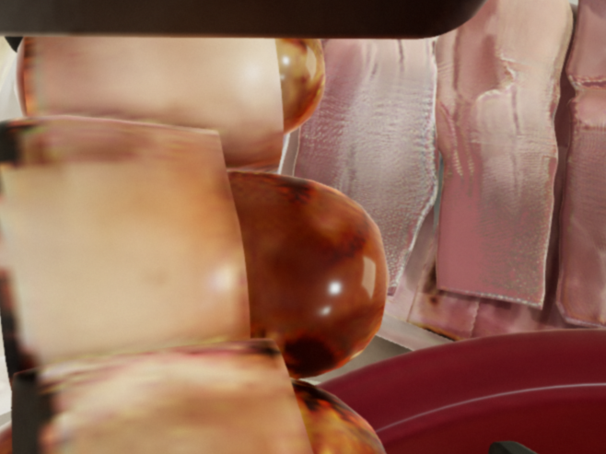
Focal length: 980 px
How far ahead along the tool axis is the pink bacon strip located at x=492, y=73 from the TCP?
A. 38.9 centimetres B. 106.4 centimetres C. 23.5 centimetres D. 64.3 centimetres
C
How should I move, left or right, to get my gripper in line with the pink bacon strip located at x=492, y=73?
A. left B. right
B
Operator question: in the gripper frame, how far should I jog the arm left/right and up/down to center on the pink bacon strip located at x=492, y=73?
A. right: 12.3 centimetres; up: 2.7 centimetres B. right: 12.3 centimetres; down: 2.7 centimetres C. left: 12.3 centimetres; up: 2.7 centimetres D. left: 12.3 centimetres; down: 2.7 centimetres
B
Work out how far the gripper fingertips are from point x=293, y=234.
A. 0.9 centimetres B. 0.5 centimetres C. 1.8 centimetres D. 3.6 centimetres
D
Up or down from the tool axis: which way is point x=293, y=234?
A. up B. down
A
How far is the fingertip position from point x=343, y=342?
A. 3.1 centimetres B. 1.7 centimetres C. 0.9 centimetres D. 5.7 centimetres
A
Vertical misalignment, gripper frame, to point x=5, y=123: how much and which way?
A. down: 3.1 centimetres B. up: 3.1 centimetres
B
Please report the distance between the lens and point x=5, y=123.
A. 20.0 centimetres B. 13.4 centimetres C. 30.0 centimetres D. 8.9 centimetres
B
